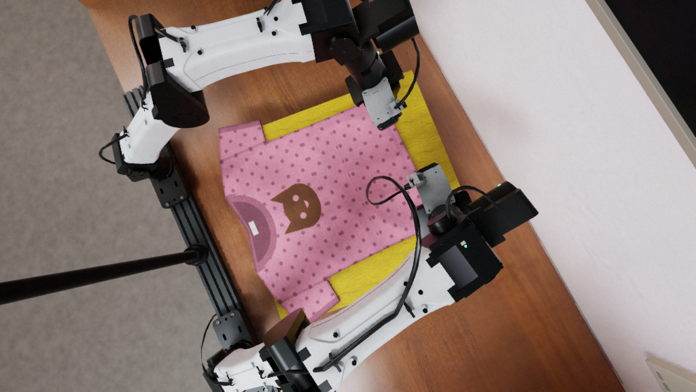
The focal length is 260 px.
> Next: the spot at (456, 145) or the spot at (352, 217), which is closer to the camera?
The spot at (352, 217).
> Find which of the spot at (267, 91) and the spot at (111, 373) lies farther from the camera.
The spot at (111, 373).
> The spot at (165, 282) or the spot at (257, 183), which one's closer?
The spot at (257, 183).
